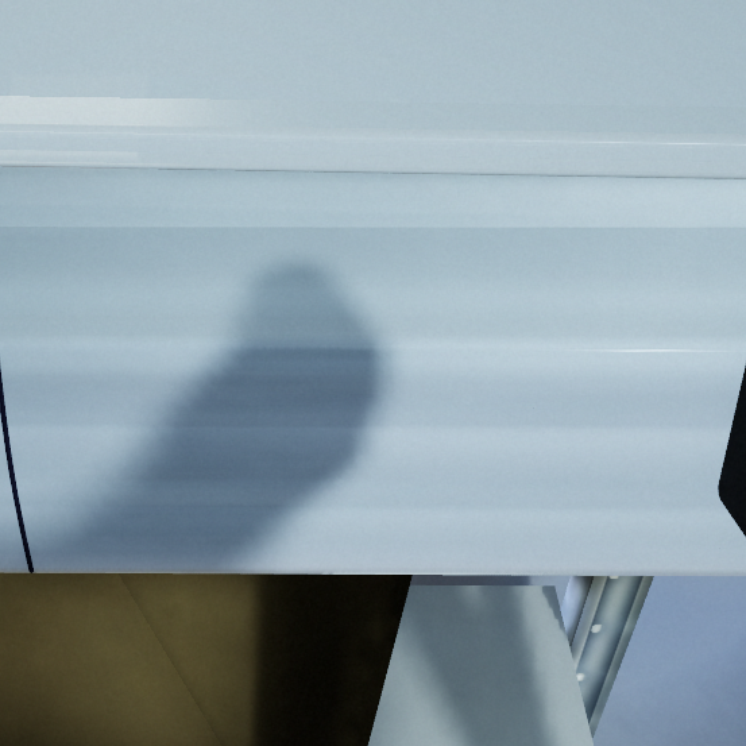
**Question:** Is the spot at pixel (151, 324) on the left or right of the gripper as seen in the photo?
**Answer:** left

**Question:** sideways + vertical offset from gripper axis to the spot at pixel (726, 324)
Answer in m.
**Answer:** right: 0.065 meters; down: 0.029 meters

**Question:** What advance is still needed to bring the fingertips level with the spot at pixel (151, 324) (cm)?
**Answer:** 6.9 centimeters

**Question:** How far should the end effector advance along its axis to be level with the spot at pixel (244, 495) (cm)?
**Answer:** 7.1 centimeters

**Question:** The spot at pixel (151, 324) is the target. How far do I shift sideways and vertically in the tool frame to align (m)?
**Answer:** left: 0.011 meters; down: 0.029 meters

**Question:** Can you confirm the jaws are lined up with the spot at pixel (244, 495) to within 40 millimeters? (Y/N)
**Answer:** N

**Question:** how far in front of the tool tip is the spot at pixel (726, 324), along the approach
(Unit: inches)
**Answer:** 2.7 inches

